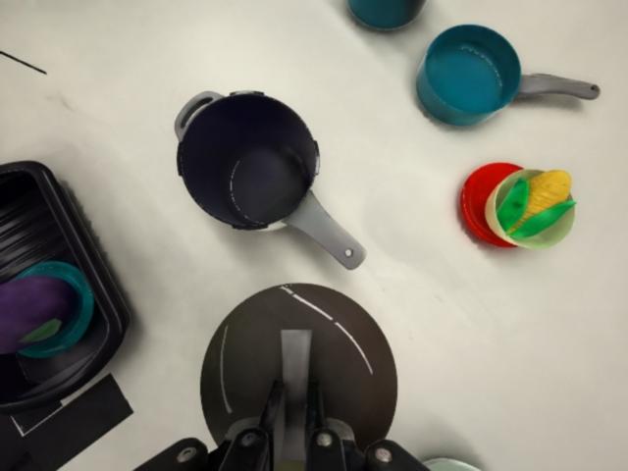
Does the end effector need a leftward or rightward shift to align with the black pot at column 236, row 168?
Left.
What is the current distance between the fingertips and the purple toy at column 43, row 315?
0.254 m.
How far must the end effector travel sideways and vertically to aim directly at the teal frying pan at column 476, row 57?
0.218 m right / 0.330 m up.
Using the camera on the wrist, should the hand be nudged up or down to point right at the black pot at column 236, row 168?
Up.
